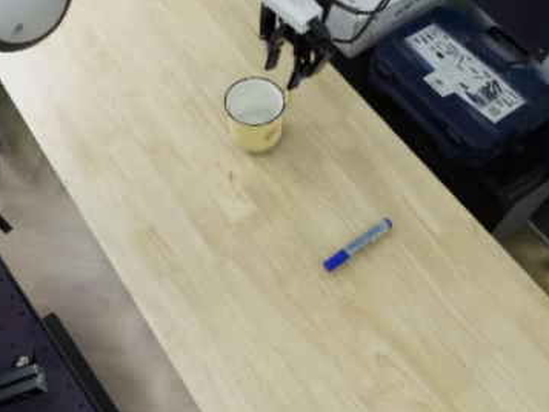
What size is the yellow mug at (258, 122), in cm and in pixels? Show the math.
Real size ≈ 11.8 cm
Opposite edges: (258, 77), (258, 150)
Size in pixels = 150 - 77 = 73 px
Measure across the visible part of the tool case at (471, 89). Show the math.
Real size ≈ 38.7 cm
Opposite edges: (404, 24), (521, 138)
Size in pixels = √((521 - 404)² + (138 - 24)²) = 163 px
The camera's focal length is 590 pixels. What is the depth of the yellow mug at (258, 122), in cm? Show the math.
Depth = focal length × real size / size in pixels = 590 × 11.8 / 73 = 95.4 cm
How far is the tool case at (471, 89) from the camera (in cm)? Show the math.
Depth = focal length × real size / size in pixels = 590 × 38.7 / 163 = 140.1 cm
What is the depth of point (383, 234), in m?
0.924
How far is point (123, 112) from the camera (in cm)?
102.6
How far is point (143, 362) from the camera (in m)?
1.510
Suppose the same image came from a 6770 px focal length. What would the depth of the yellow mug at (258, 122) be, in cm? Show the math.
Depth = focal length × real size / size in pixels = 6770 × 11.8 / 73 = 1094.3 cm
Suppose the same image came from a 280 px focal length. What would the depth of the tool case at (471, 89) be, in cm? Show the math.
Depth = focal length × real size / size in pixels = 280 × 38.7 / 163 = 66.5 cm
